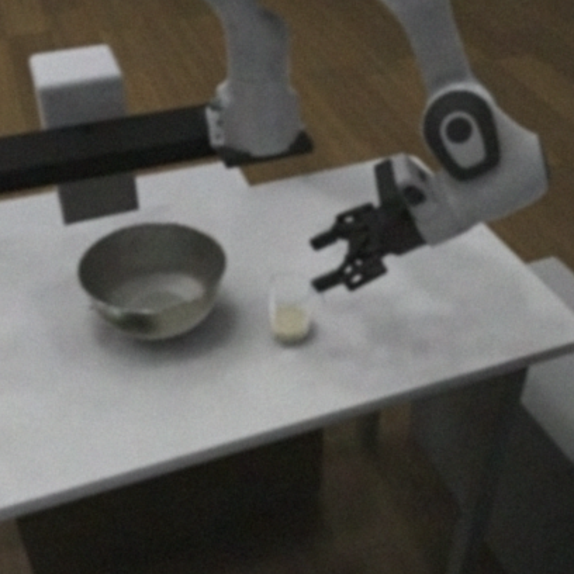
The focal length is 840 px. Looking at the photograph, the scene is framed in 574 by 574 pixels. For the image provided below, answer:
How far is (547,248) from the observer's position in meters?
2.66

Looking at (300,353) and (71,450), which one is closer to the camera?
(71,450)

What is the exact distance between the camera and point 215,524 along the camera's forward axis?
1848mm

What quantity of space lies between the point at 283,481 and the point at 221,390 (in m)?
0.75

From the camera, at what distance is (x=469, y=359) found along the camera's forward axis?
1207 mm

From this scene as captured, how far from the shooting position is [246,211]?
1498 mm

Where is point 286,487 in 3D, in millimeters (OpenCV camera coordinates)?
(-2, 444, 1866)

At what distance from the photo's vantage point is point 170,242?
1.32 meters

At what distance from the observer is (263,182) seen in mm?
2964

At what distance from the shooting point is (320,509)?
1.89 meters

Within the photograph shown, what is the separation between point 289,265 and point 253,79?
1.137ft

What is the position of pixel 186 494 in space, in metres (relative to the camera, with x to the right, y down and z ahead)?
(-0.210, 0.432, 1.747)

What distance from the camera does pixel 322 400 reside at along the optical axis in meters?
1.14

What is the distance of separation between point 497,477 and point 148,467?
0.70 m

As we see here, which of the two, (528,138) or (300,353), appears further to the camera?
(300,353)

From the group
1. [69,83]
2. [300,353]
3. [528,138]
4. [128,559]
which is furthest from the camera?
[128,559]

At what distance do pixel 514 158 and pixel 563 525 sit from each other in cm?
77.3
